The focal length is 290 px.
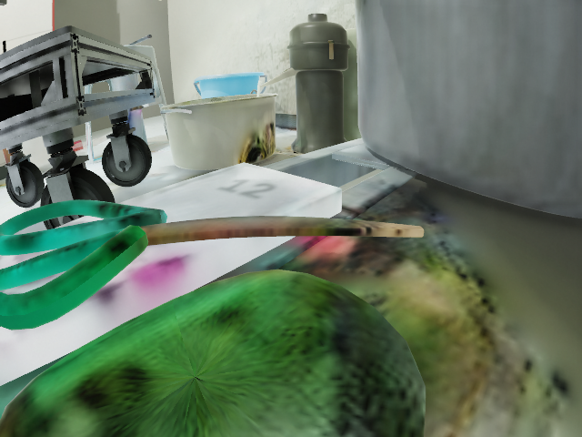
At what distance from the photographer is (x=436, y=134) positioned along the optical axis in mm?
196

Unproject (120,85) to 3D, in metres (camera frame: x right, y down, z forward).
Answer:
(-0.731, -0.571, 1.003)

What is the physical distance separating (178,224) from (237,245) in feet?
0.09

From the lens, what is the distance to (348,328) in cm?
8.0

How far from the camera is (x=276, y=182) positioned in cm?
18.4

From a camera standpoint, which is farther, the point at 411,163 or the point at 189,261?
the point at 411,163

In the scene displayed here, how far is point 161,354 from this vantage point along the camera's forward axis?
0.07 m

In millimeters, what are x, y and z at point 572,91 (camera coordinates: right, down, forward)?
(182, -82, 111)

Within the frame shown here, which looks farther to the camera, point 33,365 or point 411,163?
point 411,163

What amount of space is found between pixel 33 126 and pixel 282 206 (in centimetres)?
38.0

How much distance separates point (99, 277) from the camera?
0.08 m

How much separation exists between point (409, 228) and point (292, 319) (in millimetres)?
70

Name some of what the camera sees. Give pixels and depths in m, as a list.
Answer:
- green scissors [105, 238]: 0.092 m
- dark grey cylinder [315, 132]: 0.911 m
- steel pot [235, 123]: 0.814 m

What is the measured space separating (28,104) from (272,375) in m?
0.76

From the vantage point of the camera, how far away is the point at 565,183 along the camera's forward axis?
137 millimetres

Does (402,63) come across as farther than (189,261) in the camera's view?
Yes

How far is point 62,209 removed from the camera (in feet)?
0.47

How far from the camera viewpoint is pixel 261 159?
926mm
